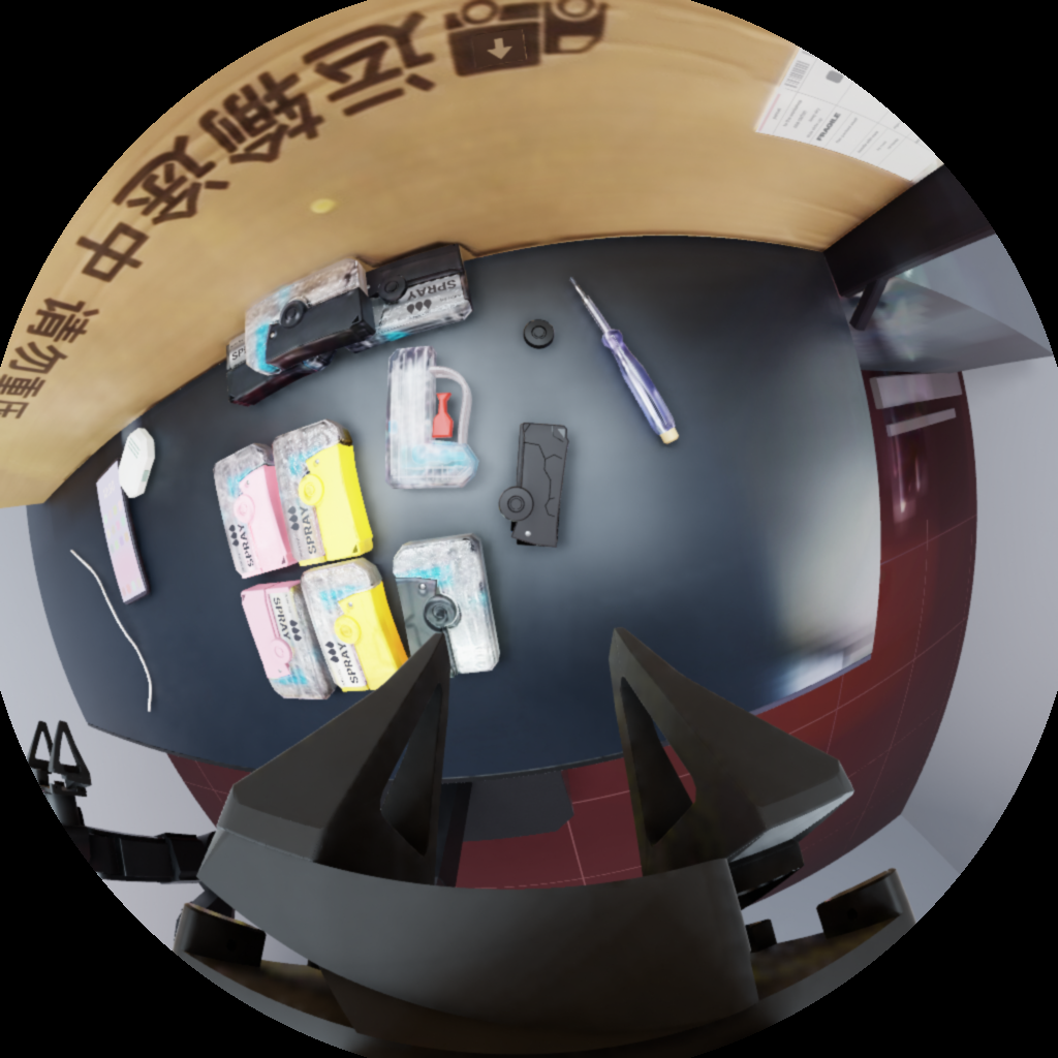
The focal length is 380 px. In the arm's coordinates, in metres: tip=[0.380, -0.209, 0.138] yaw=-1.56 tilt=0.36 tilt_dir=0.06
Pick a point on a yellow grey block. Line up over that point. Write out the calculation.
Yellow grey block: at (328, 534)
Spot straight below the gripper: (527, 556)
Offset right in the picture ~ -0.129 m
Offset up in the picture ~ 0.020 m
Picture right, in the arm's axes = (cos(yaw), sin(yaw)) = (cos(-1.56), sin(-1.56)) = (0.011, -1.000)
Picture up, in the arm's axes = (-sin(yaw), cos(yaw)) = (1.000, 0.011)
Move = offset right * picture right + offset up * picture up = -0.129 * (0.011, -1.000) + 0.020 * (1.000, 0.011) = (0.019, 0.129) m
Target = tip + move = (0.380, -0.209) + (0.019, 0.129) = (0.399, -0.080) m
Length of the move = sqrt(0.019**2 + 0.129**2) = 0.130 m
Lined up already (within 0.02 m)? 0.130 >= 0.02, so no
